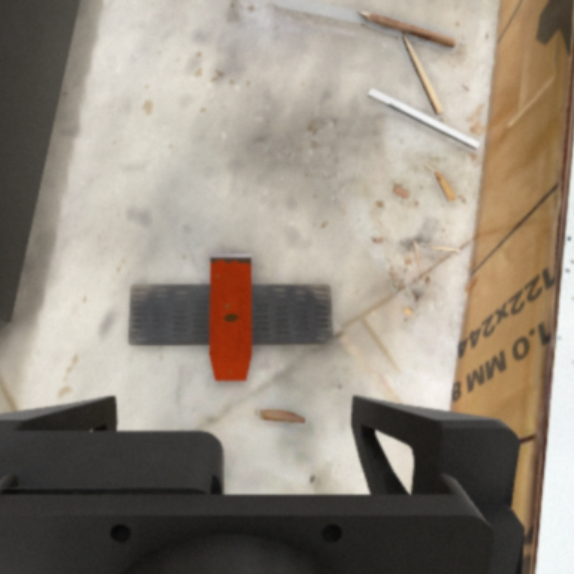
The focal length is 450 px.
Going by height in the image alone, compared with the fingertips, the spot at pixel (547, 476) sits lower.
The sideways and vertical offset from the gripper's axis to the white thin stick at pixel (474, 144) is 212 mm to the right and 130 mm up.
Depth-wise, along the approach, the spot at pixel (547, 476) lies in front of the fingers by 44 mm.
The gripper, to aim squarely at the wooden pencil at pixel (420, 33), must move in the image up.
